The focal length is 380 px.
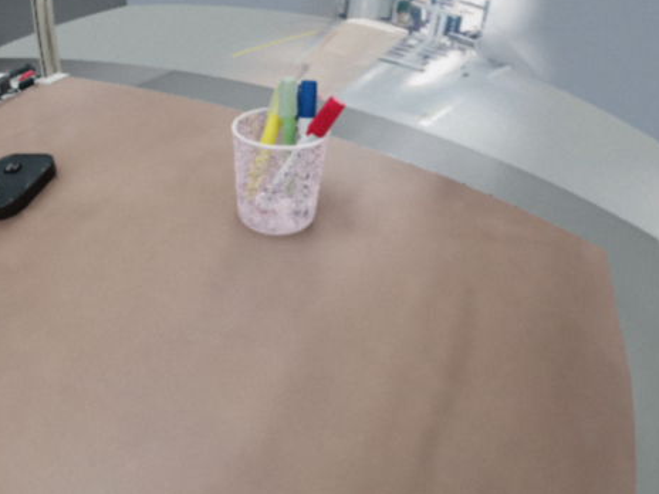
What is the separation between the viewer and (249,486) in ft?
0.65

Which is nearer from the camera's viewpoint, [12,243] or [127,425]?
[127,425]

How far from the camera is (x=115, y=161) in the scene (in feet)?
1.45

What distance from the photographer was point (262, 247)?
0.35 m

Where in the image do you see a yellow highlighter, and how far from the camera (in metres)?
(273, 129), 0.359 metres

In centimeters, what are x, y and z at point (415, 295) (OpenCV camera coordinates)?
(7.6, 4.3, 33.2)

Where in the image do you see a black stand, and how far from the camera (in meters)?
(0,202), 0.331 meters

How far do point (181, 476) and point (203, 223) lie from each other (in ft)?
0.79

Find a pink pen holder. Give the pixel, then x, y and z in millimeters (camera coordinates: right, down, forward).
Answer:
[260, 226], at (-65, -20, 362)

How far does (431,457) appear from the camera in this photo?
0.22 meters

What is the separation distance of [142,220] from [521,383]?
1.266 ft

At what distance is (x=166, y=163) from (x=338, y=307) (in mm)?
293

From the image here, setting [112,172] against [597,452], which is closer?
[597,452]

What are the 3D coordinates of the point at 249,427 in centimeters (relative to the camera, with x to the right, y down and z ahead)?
(-5.2, 11.7, 22.6)

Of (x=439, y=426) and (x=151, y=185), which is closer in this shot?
(x=439, y=426)

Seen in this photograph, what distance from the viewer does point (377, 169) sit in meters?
0.49

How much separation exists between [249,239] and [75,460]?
0.24 metres

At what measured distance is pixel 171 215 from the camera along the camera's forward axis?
37.3 cm

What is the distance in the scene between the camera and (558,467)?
8.61 inches

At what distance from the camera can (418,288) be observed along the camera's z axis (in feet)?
1.11
